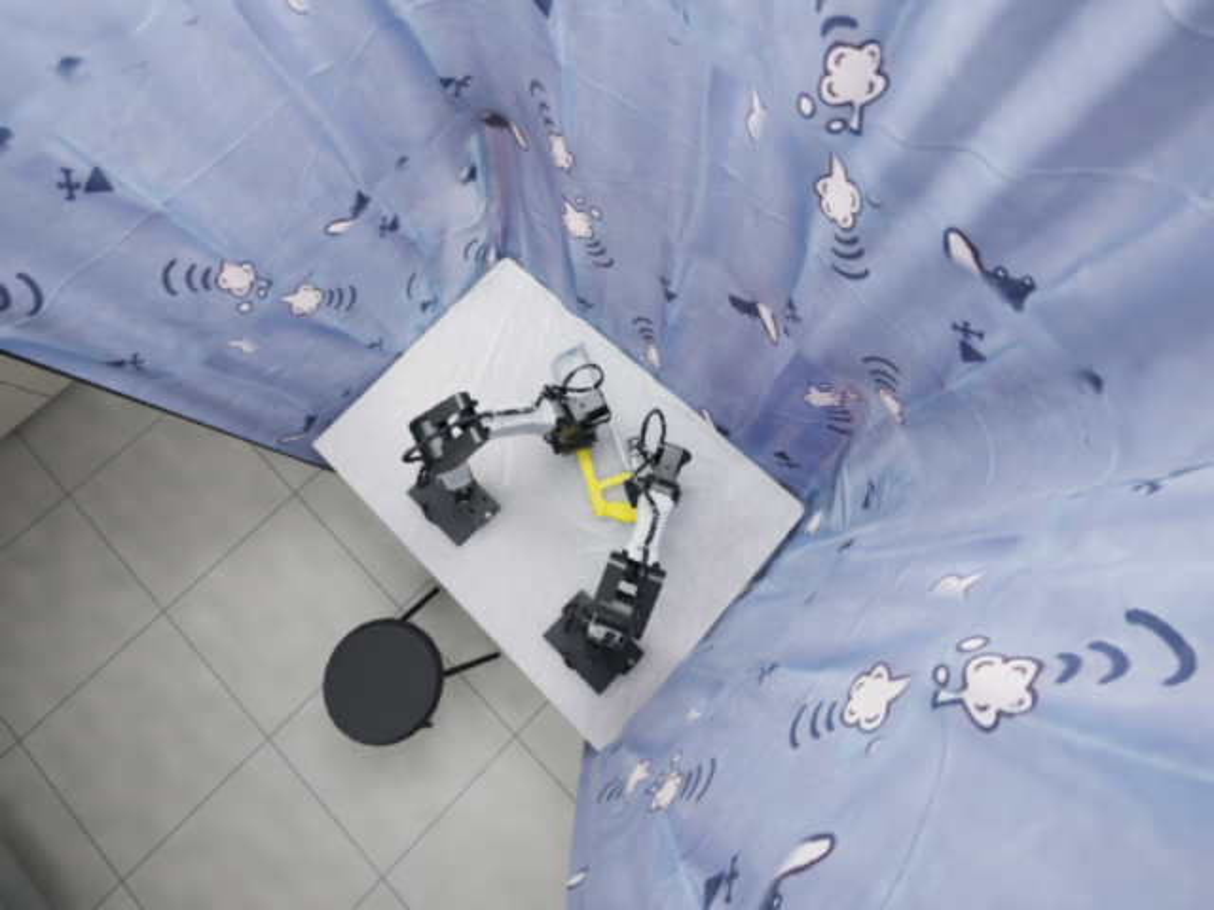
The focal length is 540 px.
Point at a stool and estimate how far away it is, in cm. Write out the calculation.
Location: (376, 691)
Opposite edges: (358, 625), (435, 710)
Apparent size = √((435 - 358)² + (710 - 625)²) = 115 px
Physical size ≈ 31.6 cm
Distance = focal length · physical size / apparent size = 540 · 31.6 / 115 = 148.4 cm
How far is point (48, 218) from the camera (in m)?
0.636
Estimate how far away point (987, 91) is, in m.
0.418
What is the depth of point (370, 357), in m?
1.285
